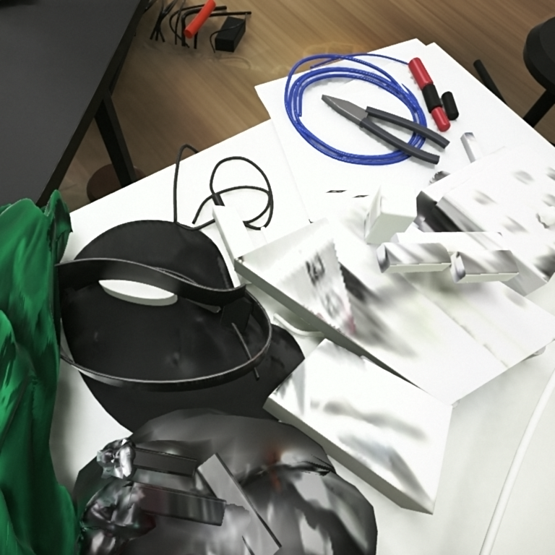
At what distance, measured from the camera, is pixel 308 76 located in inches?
25.93

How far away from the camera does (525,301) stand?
1.473 feet

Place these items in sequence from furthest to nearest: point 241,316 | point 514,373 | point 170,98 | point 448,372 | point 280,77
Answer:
point 280,77 → point 170,98 → point 514,373 → point 241,316 → point 448,372

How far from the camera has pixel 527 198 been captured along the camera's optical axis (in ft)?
1.675

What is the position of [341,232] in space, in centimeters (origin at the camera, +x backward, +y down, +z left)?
(-46.2, -5.0, -7.1)

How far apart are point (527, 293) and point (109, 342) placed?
0.486 m

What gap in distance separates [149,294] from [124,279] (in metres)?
0.031

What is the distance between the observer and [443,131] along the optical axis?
64.3cm

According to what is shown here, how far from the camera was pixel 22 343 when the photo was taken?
0.353 meters

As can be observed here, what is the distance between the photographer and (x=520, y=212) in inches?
19.70

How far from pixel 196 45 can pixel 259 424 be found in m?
1.657

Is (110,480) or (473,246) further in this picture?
(473,246)

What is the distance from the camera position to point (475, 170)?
21.51 inches

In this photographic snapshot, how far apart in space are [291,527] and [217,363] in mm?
178

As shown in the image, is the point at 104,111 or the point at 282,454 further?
the point at 104,111

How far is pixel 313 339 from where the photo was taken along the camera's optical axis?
492 mm

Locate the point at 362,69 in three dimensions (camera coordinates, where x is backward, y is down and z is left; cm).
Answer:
(-70.3, -34.9, -14.2)
